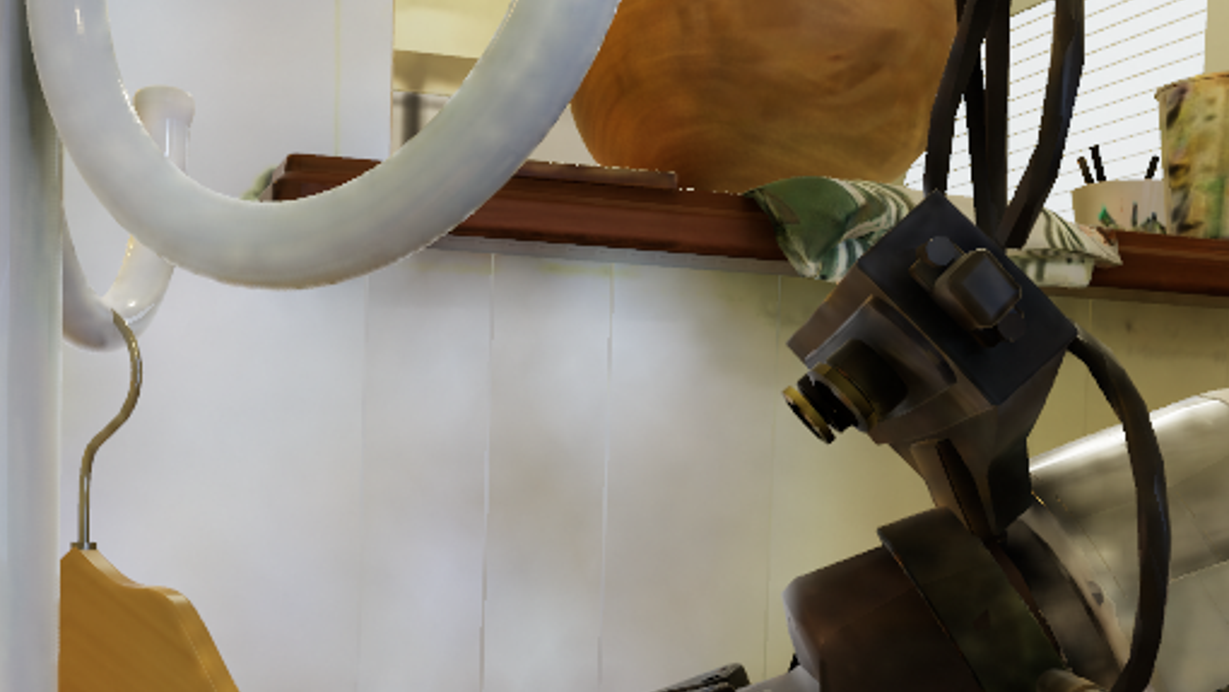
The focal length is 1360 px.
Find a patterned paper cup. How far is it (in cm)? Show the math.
Location: (1225, 148)
Edges: (1210, 238), (1225, 72)
Apparent size = sqrt((1225 - 1210)^2 + (238 - 72)^2) = 167 px
True size ≈ 11.2 cm
Distance = focal length * true size / apparent size = 1360 * 11.2 / 167 = 91.2 cm
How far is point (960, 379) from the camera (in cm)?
25.8
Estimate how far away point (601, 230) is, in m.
0.813
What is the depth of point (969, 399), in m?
0.263
